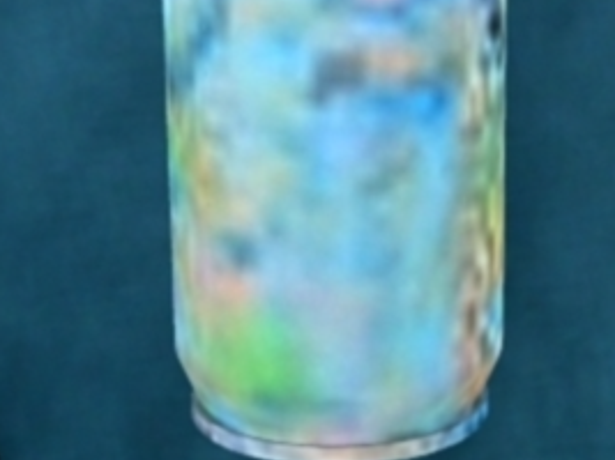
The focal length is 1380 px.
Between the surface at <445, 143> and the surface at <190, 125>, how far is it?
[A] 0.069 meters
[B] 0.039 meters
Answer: [B] 0.039 meters
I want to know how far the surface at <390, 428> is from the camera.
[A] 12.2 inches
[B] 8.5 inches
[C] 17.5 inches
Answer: [B] 8.5 inches
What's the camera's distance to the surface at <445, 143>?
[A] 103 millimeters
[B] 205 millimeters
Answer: [B] 205 millimeters
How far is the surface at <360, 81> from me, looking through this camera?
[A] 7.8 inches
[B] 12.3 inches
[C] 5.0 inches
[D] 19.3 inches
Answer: [A] 7.8 inches
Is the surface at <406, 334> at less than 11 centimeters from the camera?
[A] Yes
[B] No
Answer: [B] No
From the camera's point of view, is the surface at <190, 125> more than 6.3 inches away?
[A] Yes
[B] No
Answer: [A] Yes
